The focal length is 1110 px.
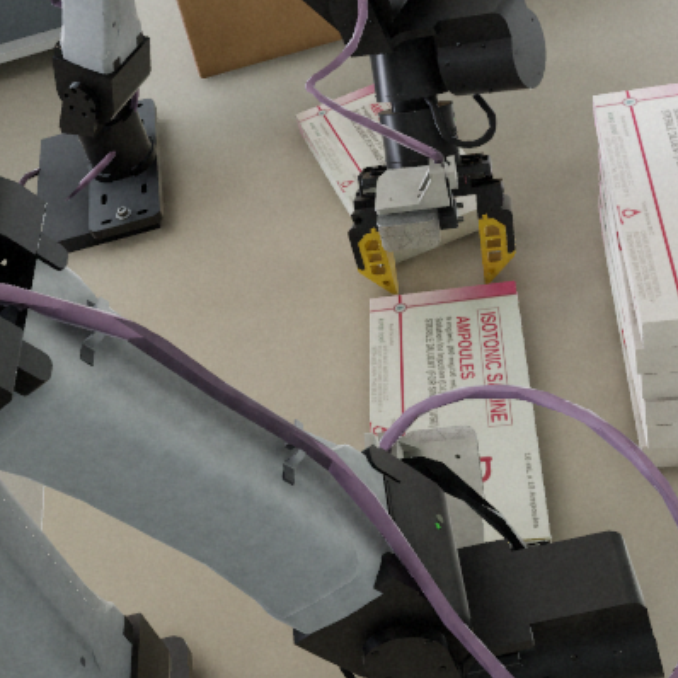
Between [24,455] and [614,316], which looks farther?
[614,316]

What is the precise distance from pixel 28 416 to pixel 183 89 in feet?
2.91

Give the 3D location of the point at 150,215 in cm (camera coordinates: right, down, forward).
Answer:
(-17.3, -11.3, 100.1)

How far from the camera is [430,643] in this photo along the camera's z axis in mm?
453

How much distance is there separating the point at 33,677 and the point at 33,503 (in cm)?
137.5

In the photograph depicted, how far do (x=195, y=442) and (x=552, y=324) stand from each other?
50.9 cm

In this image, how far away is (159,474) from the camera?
1.271 ft

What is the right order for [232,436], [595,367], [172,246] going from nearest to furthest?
[232,436]
[595,367]
[172,246]

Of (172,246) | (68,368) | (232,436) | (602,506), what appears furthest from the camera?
(172,246)

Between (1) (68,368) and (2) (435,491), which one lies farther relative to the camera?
(2) (435,491)

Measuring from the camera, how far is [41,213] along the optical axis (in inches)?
14.90

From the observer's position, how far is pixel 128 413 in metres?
0.37

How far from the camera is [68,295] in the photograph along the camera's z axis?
37.1 centimetres

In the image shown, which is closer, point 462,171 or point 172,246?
point 462,171

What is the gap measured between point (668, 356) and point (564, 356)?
15.8 centimetres

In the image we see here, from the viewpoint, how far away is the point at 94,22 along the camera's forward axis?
2.965 ft

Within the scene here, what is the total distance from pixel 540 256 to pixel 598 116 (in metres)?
0.15

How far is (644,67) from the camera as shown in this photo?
1035 mm

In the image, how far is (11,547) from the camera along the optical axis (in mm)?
446

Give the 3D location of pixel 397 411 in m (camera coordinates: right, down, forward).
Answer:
(0.041, 0.050, 0.792)

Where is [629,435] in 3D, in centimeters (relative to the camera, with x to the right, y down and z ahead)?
(19.4, 6.3, 77.0)

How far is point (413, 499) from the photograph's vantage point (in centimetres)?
47.7

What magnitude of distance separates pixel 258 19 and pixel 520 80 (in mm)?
457
